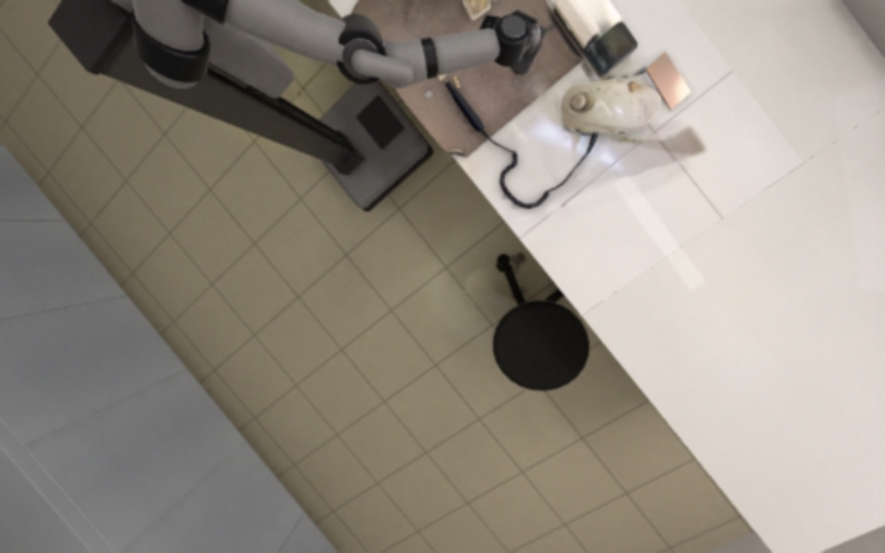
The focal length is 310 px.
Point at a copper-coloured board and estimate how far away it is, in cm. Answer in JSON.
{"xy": [656, 72], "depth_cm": 77.8}
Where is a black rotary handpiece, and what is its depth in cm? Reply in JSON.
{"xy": [465, 109], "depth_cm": 83.6}
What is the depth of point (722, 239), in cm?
82.1
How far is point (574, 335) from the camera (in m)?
1.215
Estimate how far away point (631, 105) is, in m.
0.741
